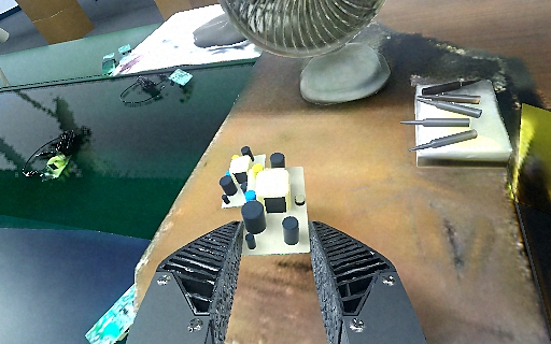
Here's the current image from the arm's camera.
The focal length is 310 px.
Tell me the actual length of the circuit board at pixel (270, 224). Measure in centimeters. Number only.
5.6
